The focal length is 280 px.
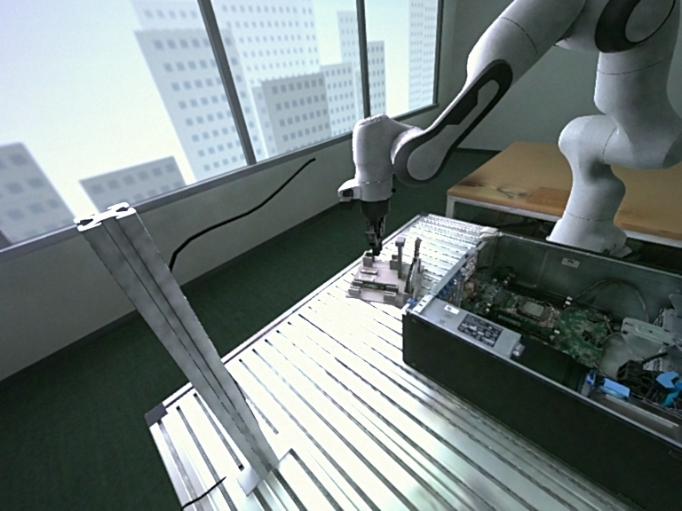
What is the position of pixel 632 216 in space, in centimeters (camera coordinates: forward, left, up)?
(118.4, -123.8, 16.4)

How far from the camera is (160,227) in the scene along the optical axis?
6.918 feet

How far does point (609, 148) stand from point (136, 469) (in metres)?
2.127

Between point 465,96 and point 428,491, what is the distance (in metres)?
0.677

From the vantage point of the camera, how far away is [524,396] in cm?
45.2

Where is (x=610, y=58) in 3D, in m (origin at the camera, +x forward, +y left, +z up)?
(0.559, -0.540, 0.396)

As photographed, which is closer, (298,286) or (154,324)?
(154,324)

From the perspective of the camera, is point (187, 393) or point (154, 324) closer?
point (154, 324)

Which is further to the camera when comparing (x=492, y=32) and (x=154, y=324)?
(x=492, y=32)

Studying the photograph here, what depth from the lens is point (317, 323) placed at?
797mm

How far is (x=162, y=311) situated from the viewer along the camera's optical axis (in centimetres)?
29.2

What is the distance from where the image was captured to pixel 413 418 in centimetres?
56.7

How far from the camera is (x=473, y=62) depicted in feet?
1.690

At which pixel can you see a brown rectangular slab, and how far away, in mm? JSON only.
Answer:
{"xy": [554, 193], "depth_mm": 1442}

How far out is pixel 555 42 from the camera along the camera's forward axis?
502 millimetres

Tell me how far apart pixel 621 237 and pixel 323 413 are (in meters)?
0.957

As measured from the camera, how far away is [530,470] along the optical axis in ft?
1.528

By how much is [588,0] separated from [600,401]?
2.152ft
